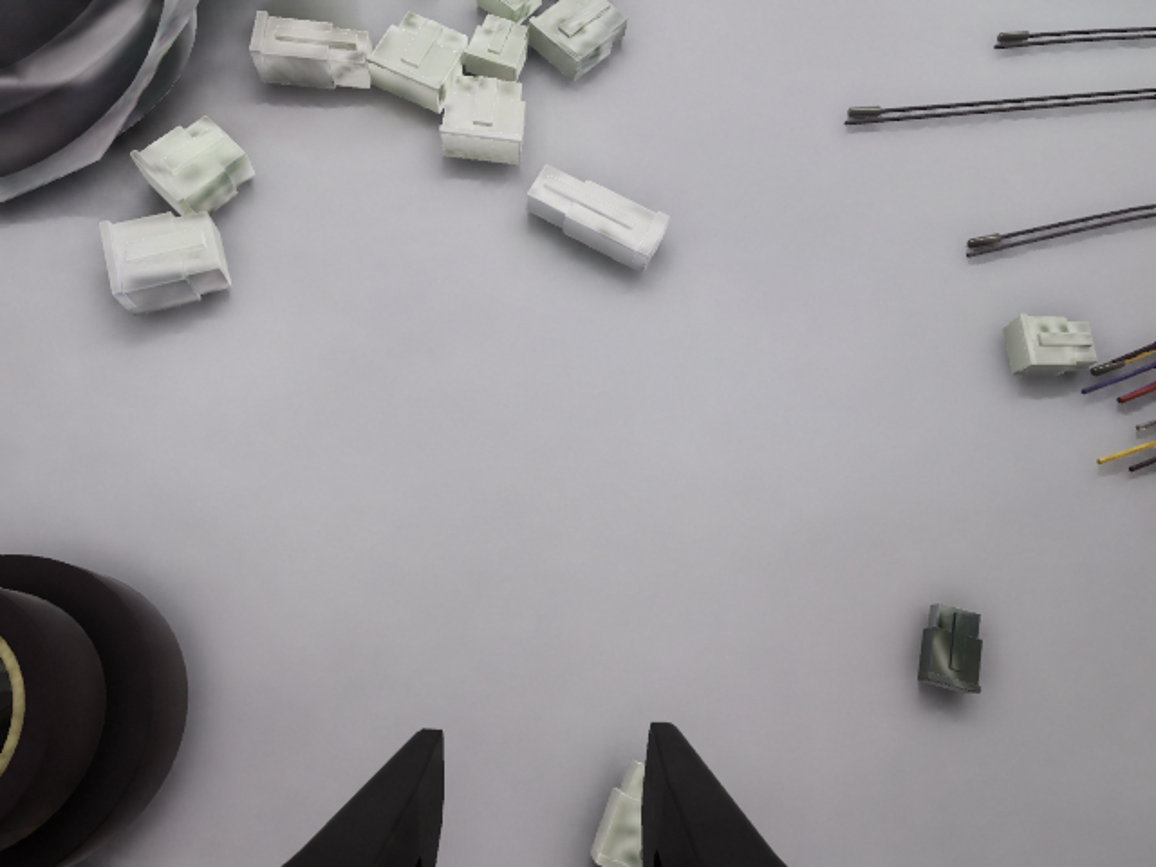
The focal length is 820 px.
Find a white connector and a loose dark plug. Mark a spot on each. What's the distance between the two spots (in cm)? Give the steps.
White connector: pixel (210, 168), depth ≈ 20.1 cm
Loose dark plug: pixel (941, 651), depth ≈ 18.6 cm
Difference across the image ≈ 20.7 cm
Depth difference = 20.1 − 18.6 = 1.5 cm
Straight-line distance = √(difference across the image² + depth difference²) = √(20.7² + 1.5²) = 20.8 cm
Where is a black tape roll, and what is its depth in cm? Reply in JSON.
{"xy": [147, 710], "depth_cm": 15.5}
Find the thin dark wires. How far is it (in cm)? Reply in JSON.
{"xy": [1149, 206], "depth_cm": 23.4}
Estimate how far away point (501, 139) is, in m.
0.21
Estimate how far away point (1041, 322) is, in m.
0.21
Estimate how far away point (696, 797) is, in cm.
8.1
